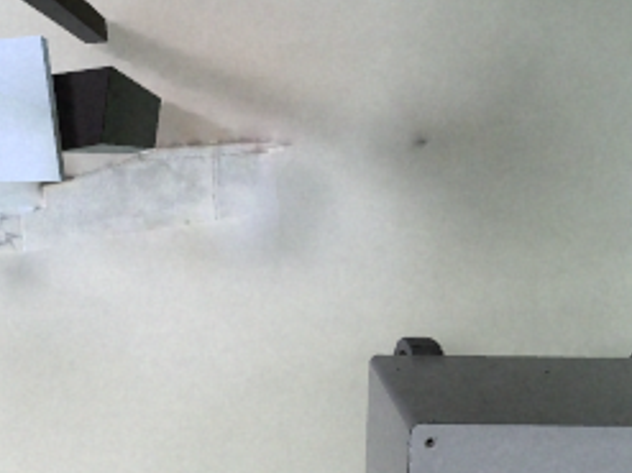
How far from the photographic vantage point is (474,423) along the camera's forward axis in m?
0.573

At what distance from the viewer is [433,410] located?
59.6 cm

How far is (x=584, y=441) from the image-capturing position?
0.586 meters

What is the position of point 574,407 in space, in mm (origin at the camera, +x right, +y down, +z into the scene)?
(251, 169, 622)

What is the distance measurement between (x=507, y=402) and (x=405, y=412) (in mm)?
109

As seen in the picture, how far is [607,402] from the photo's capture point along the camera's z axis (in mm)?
640

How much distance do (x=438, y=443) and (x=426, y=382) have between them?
0.104 metres

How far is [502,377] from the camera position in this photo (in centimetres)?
69.8

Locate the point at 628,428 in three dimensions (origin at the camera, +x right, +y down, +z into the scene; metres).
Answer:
(0.284, 0.178, 0.589)

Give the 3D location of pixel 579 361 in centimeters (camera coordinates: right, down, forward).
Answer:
(31.5, 15.3, 76.6)

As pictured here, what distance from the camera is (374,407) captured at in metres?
0.720

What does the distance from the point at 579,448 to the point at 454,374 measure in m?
0.148

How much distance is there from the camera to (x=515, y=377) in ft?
2.299

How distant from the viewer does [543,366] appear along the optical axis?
0.740 metres

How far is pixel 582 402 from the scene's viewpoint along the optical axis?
636 millimetres

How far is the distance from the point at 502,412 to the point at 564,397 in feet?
0.291
